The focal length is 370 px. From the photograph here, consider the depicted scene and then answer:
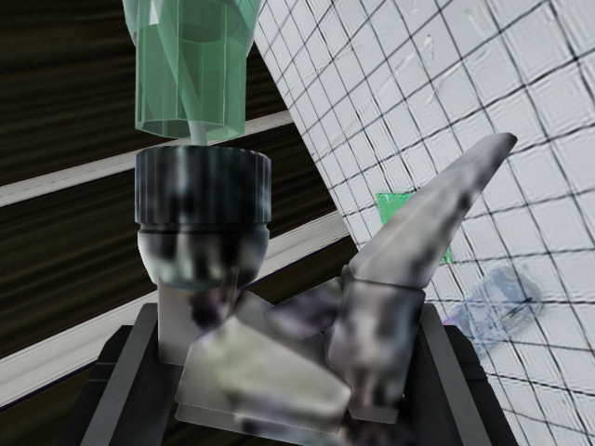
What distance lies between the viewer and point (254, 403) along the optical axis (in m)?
0.084

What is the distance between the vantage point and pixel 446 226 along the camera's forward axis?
0.079 meters

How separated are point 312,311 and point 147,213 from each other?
42 mm

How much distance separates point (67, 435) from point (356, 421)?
2.38 inches

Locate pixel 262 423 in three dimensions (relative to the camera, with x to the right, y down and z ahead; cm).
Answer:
(-0.8, 4.7, 8.7)

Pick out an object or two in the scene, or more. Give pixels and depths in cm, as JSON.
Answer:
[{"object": "translucent blue plastic container", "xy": [494, 304], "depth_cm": 38.7}]

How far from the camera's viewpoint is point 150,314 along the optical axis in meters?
0.089

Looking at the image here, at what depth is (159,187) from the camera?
0.077 m

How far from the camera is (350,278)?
82 mm

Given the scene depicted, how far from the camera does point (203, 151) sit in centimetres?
7.6

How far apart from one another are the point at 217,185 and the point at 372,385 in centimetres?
5.7

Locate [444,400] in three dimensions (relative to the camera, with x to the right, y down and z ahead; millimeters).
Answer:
(29, 34, 72)

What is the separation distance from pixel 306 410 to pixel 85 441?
44 mm

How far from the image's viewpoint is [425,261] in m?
0.080

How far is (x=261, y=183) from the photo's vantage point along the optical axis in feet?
0.278
